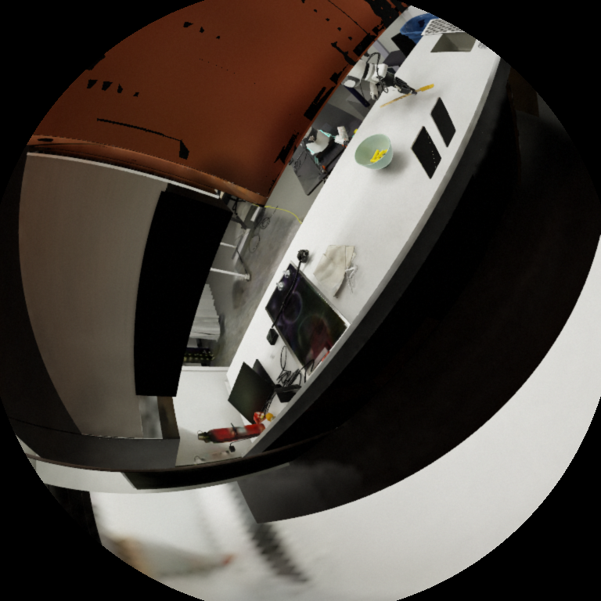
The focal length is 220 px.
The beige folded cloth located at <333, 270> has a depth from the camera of 0.824 metres.
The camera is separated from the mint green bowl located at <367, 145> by 0.699 metres.
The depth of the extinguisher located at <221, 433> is 0.872 metres.
